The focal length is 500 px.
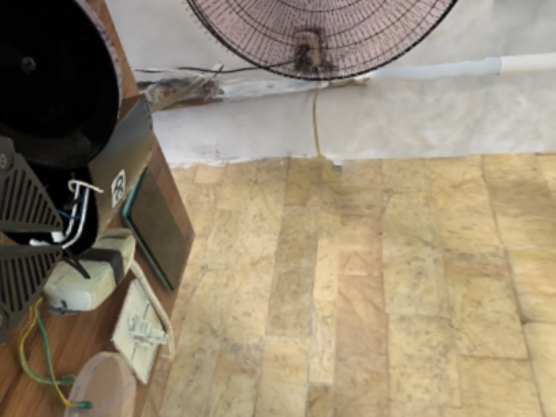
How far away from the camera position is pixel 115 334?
0.492 m

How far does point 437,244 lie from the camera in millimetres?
1372

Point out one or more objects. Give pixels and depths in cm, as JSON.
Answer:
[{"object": "black phone", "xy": [165, 259], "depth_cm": 62.7}, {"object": "cream switch plate", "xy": [142, 331], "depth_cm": 53.5}]

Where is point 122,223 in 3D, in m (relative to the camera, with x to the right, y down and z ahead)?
(-0.172, 0.017, 0.535)

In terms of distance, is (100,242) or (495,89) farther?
(495,89)

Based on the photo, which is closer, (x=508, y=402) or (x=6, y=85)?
(x=6, y=85)

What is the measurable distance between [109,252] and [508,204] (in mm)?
1275

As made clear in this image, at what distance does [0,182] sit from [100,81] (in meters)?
0.151

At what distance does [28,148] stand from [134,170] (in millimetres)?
80

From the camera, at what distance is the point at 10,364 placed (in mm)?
361

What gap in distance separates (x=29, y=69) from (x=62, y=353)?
10.06 inches

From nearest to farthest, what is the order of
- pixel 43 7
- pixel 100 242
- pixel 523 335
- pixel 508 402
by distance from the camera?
1. pixel 43 7
2. pixel 100 242
3. pixel 508 402
4. pixel 523 335

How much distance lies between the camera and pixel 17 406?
0.369m

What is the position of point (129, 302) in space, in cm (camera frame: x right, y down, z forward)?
(-16.1, 10.1, 52.6)

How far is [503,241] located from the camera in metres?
1.352

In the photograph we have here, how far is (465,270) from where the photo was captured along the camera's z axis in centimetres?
130.7

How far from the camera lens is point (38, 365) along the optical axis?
1.295 feet

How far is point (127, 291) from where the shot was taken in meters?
0.523
